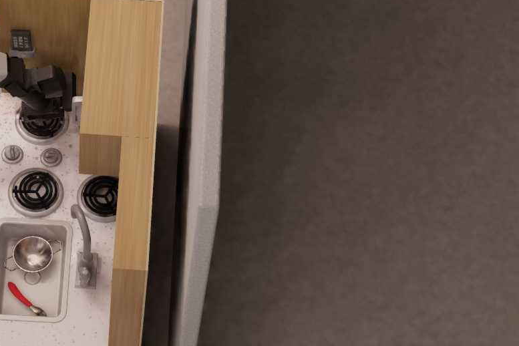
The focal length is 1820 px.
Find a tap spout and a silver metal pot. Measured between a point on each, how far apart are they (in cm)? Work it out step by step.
Tap spout: pixel (76, 209), depth ~ 418.3 cm
Silver metal pot: pixel (29, 252), depth ~ 441.1 cm
Gap across the image ~ 17.0 cm
Depth gap = 441.1 - 418.3 = 22.8 cm
Distance = sqrt(gap across the image**2 + depth gap**2) = sqrt(17.0**2 + 22.8**2) = 28.4 cm
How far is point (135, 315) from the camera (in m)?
4.033
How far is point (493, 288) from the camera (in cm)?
503.6
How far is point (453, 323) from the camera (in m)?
4.976
